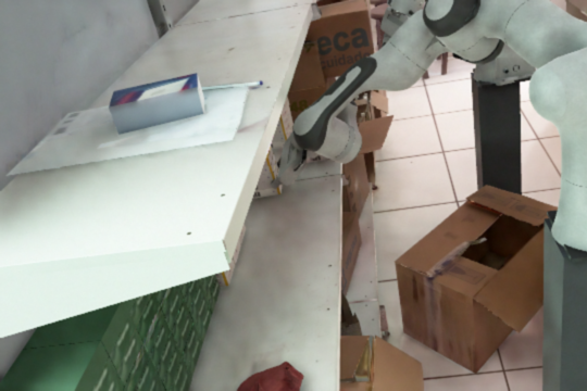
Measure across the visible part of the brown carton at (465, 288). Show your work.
Actual size ≈ 60.7 cm
Endpoints: (413, 337), (555, 206)
Size in pixels = √((555 − 413)² + (337 − 206)²) = 193 px
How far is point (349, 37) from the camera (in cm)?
185.5
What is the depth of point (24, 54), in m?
0.85
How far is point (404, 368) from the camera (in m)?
1.33
